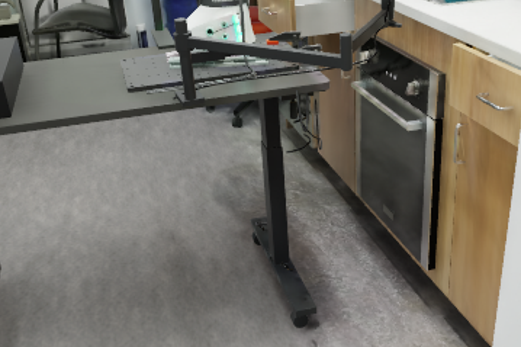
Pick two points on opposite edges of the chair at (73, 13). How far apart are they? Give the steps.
Real size ≈ 49.4 cm
Edge pixels: (35, 21), (123, 4)
Size in the image = √((123 - 35)² + (21 - 4)²) = 90 px
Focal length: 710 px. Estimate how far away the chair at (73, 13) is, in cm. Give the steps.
Depth = focal length × real size / size in the image = 710 × 49.4 / 90 = 389.7 cm
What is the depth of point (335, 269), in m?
2.425
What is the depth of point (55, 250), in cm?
265.6
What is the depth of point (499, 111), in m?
1.530
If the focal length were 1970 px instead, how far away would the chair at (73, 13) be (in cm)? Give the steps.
Depth = focal length × real size / size in the image = 1970 × 49.4 / 90 = 1081.3 cm
